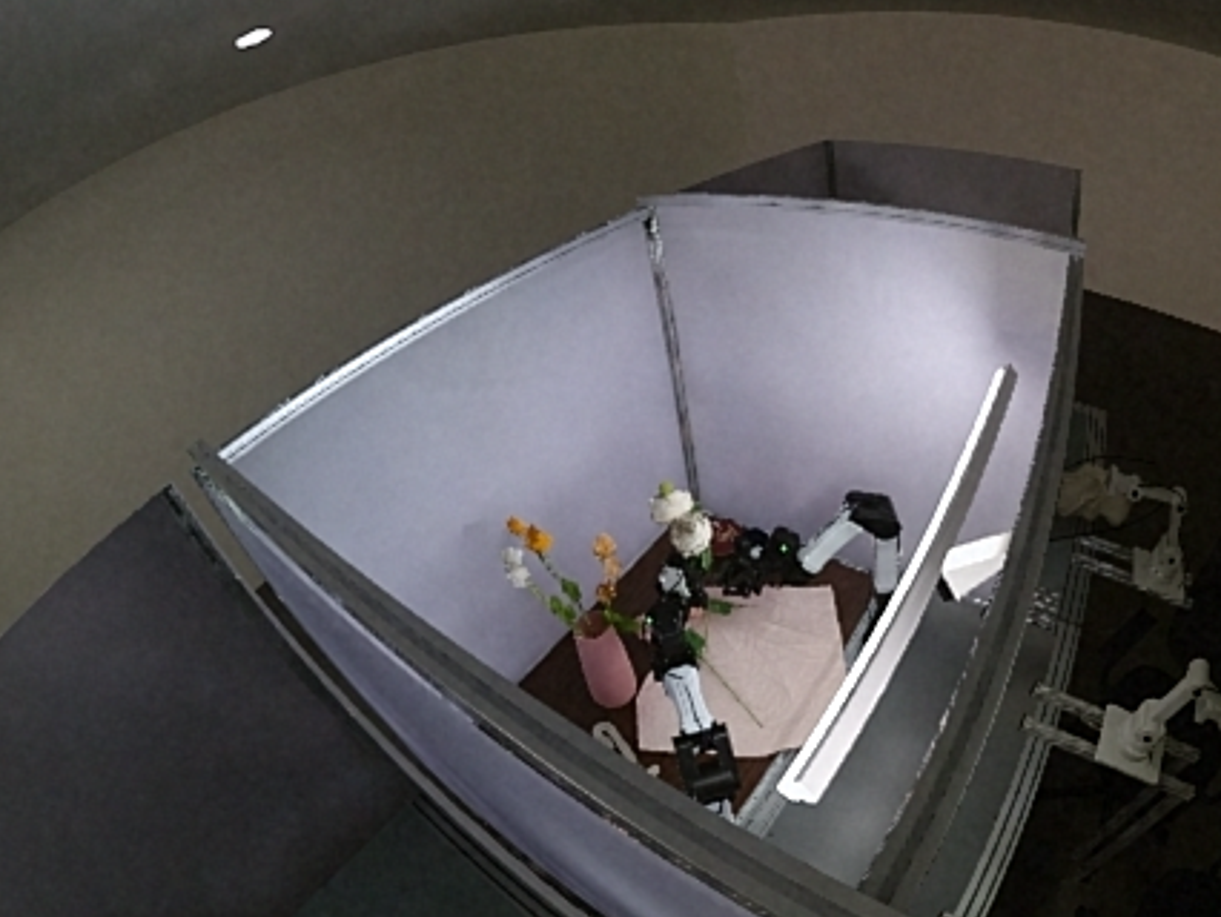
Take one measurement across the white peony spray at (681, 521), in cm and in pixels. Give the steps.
Actual size ≈ 17.6 cm
Endpoints: (659, 492), (710, 559)
Size in pixels = √((710 - 659)² + (559 - 492)²) = 84 px
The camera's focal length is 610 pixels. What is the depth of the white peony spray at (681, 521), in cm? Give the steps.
Distance = focal length × actual size / size in pixels = 610 × 17.6 / 84 = 127.8 cm
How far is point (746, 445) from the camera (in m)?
1.786
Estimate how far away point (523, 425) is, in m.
1.394
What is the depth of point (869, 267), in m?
1.172
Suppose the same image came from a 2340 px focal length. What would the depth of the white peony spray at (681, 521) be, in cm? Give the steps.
Distance = focal length × actual size / size in pixels = 2340 × 17.6 / 84 = 490.3 cm
